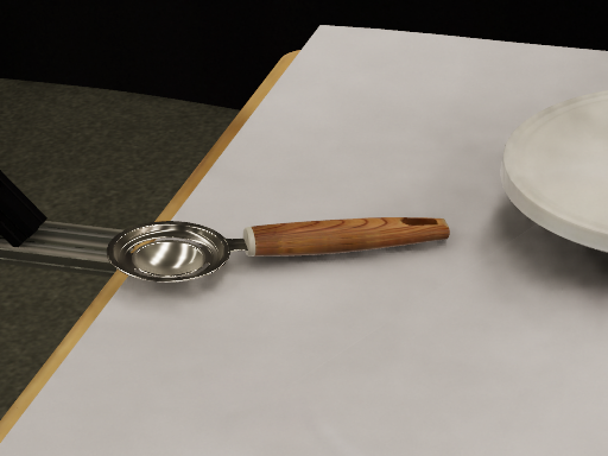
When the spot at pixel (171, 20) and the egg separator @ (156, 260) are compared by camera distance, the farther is the spot at pixel (171, 20).
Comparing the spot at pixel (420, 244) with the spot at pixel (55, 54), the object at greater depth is the spot at pixel (55, 54).
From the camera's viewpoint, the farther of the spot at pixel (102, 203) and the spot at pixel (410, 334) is the spot at pixel (102, 203).
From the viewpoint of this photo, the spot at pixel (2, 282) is 8.6 ft away.
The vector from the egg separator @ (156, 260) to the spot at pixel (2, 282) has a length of 4.2 ft.
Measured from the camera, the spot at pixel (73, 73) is 10.1 ft away.
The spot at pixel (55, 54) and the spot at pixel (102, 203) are 1.2 ft apart.
